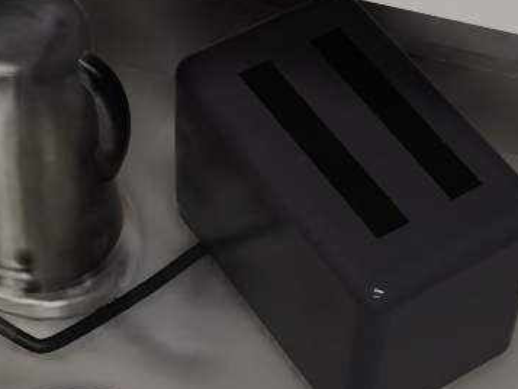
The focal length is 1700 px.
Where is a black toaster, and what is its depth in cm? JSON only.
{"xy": [427, 251], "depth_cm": 118.2}
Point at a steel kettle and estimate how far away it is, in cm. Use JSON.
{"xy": [32, 116], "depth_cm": 120.3}
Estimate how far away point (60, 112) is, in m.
1.216
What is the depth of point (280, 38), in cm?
129.8
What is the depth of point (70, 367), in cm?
133.7
